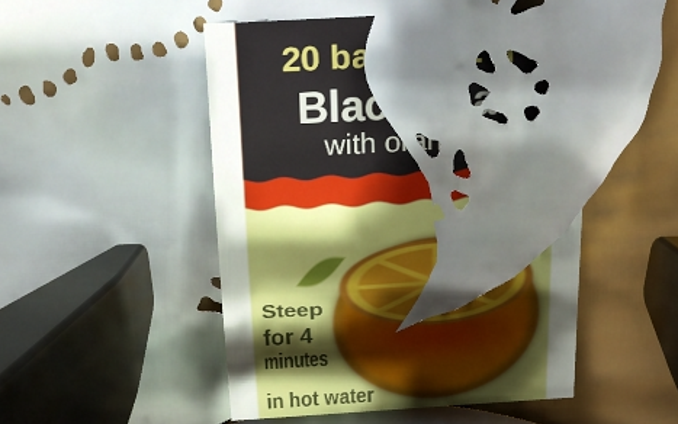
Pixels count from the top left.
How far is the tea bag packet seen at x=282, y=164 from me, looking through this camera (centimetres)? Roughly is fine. 12 centimetres.
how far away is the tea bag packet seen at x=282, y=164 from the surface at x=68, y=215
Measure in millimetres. 35 millimetres.
